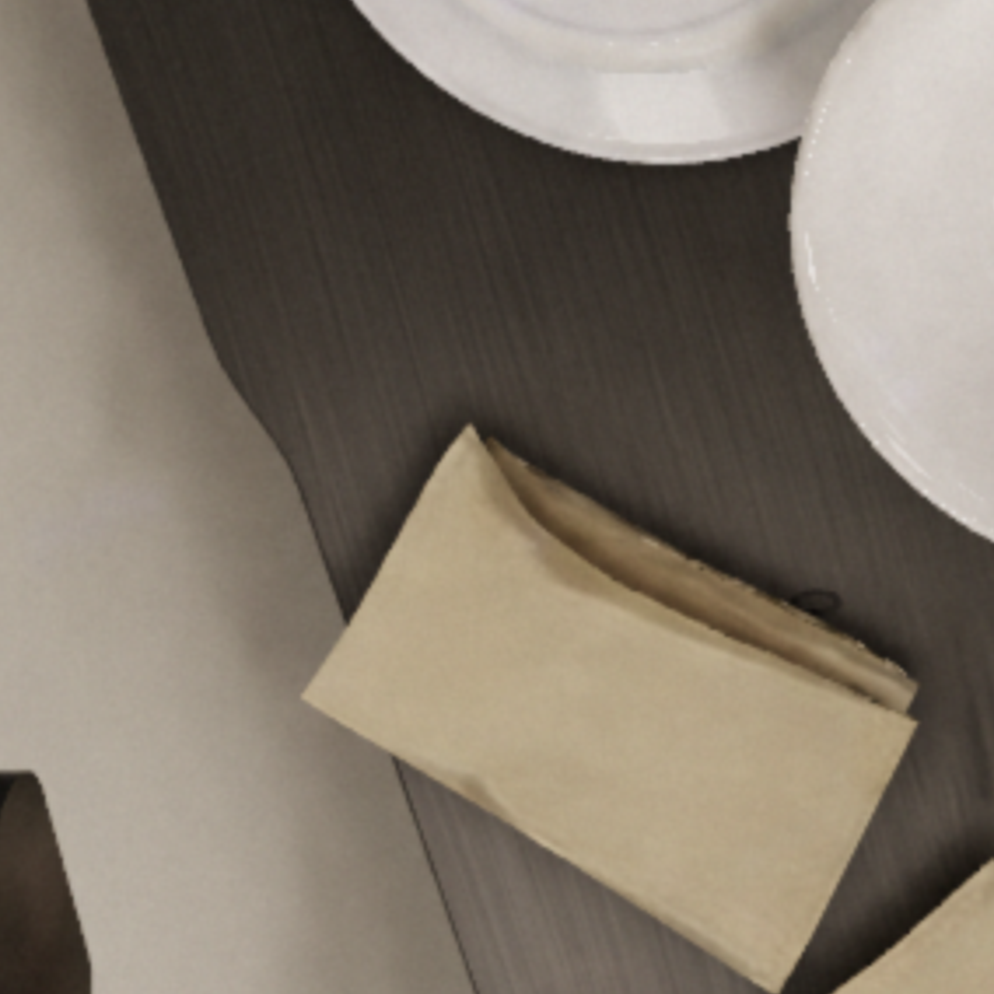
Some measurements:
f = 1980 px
the folded brown paper near 754,799 depth (mm): 541
the folded brown paper near 754,799 measured width (mm): 150
